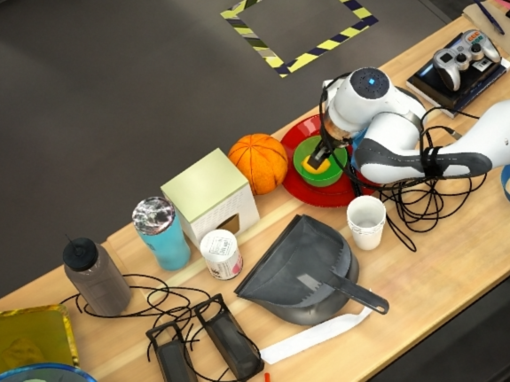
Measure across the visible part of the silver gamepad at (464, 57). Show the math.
True size: about 14.4 cm
Edges: (440, 75), (490, 40)
Size in pixels = sqrt((490 - 440)^2 + (75 - 40)^2) = 61 px
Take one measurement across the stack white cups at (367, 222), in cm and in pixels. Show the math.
True size: about 7.5 cm
Edges: (347, 222), (384, 222)
Size in pixels = 384 - 347 = 37 px
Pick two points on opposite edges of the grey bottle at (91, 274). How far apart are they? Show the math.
True size: about 8.8 cm
Edges: (75, 287), (111, 259)
Size in pixels = sqrt((111 - 75)^2 + (287 - 259)^2) = 46 px
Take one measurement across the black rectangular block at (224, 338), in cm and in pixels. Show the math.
True size: about 6.2 cm
Edges: (215, 345), (241, 328)
Size in pixels = sqrt((241 - 215)^2 + (345 - 328)^2) = 31 px
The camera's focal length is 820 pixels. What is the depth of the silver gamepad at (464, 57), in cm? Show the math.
Depth = focal length * true size / size in pixels = 820 * 14.4 / 61 = 193.6 cm
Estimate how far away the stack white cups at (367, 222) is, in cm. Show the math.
Depth = focal length * true size / size in pixels = 820 * 7.5 / 37 = 166.2 cm
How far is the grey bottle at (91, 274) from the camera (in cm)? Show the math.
Depth = focal length * true size / size in pixels = 820 * 8.8 / 46 = 156.9 cm
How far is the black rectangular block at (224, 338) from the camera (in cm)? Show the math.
Depth = focal length * true size / size in pixels = 820 * 6.2 / 31 = 164.0 cm
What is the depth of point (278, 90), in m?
3.231
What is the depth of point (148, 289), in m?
1.736
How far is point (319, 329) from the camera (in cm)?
164.6
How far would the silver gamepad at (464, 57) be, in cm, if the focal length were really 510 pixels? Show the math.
Depth = focal length * true size / size in pixels = 510 * 14.4 / 61 = 120.4 cm
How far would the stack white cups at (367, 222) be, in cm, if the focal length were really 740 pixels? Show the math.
Depth = focal length * true size / size in pixels = 740 * 7.5 / 37 = 150.0 cm
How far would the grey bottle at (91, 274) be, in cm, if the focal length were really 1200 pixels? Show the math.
Depth = focal length * true size / size in pixels = 1200 * 8.8 / 46 = 229.6 cm
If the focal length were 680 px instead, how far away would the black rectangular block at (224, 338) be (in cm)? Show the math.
Depth = focal length * true size / size in pixels = 680 * 6.2 / 31 = 136.0 cm
